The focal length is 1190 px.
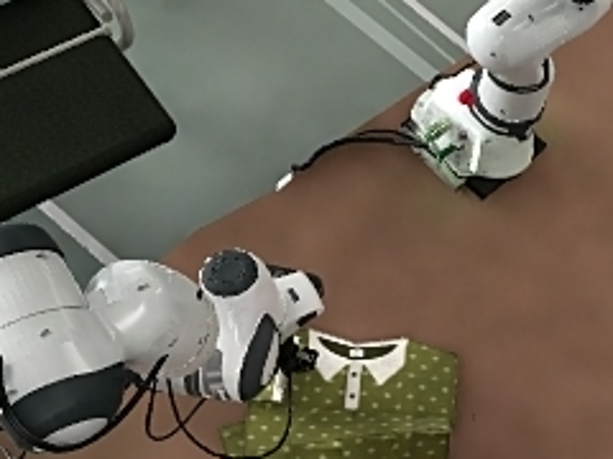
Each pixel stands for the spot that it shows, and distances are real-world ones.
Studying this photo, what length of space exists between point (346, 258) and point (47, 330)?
34.85 inches

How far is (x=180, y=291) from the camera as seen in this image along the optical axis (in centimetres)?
116.8

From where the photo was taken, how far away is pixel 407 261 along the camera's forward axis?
1953 mm

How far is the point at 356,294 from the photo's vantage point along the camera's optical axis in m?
1.914

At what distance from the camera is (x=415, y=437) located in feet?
5.653

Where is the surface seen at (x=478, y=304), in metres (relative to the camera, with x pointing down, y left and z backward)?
(0.123, -0.281, -1.920)

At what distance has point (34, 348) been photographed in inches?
41.92

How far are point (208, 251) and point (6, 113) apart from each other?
62.4cm

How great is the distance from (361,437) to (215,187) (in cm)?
124.1

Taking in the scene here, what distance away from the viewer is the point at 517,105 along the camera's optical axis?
1875 mm

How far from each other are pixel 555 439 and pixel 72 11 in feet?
4.334

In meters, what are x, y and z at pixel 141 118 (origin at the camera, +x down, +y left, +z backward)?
(-0.213, 0.314, -2.347)

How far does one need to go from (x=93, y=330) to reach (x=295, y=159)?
72.46 inches

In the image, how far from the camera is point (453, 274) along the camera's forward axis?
76.64 inches

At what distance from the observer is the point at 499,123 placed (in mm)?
1916

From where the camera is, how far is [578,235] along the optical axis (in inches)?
78.90

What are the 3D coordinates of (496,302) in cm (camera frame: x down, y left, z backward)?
(11.9, -31.1, -192.5)
